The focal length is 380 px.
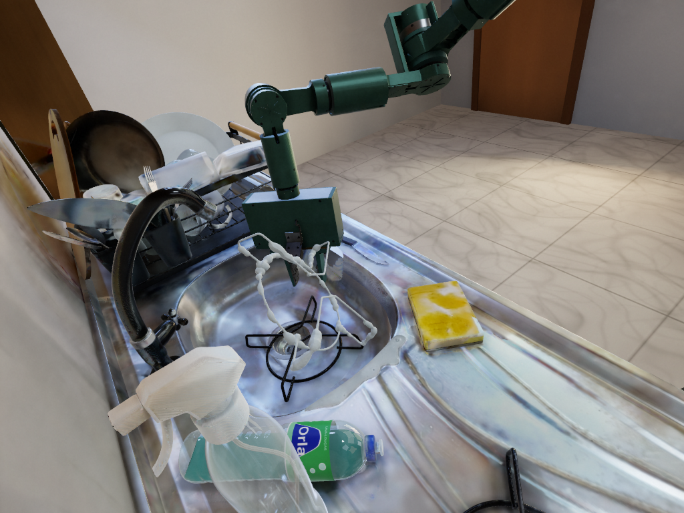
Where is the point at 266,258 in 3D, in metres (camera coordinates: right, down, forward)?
(-0.092, 0.003, 0.455)

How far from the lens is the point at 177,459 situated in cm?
44.3

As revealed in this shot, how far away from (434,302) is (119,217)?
506 millimetres

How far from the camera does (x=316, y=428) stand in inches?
15.30

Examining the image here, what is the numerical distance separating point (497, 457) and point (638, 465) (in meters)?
0.129

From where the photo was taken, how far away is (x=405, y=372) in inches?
19.32

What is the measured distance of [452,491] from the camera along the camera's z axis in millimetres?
373

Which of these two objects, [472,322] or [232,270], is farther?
[232,270]

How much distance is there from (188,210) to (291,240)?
0.276 meters

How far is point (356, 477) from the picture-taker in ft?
1.309

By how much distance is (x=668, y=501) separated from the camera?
339mm

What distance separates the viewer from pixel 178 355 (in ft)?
1.919

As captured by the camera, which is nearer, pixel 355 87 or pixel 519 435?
pixel 519 435

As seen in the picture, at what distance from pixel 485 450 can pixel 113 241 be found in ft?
2.191

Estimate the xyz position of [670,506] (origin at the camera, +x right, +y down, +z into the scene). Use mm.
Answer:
(294, 224, 336)

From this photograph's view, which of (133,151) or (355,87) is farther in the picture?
(133,151)

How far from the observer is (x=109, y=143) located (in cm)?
76.3
